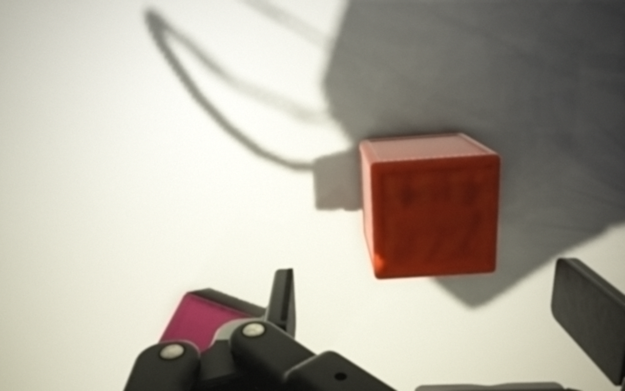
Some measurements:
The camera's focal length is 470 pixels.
From where the picture was taken, the orange block located at (x=408, y=194) is about 19.2cm away.
Looking at the spot at (x=203, y=366) and the spot at (x=335, y=318), the one further back is the spot at (x=335, y=318).
The depth of the spot at (x=489, y=254) is 19.9cm.
The range from the camera to the spot at (x=118, y=1) is 22.0cm.
A string stretched from the orange block located at (x=408, y=194) to the spot at (x=555, y=57) would measure 10.7cm.
The segment joining the spot at (x=489, y=254) and the spot at (x=223, y=206) has a length of 13.3cm.
In this image, the depth of the spot at (x=555, y=57) is roughly 22.6cm.
Straight-line distance, the spot at (x=335, y=318) to the spot at (x=118, y=1): 19.8cm.
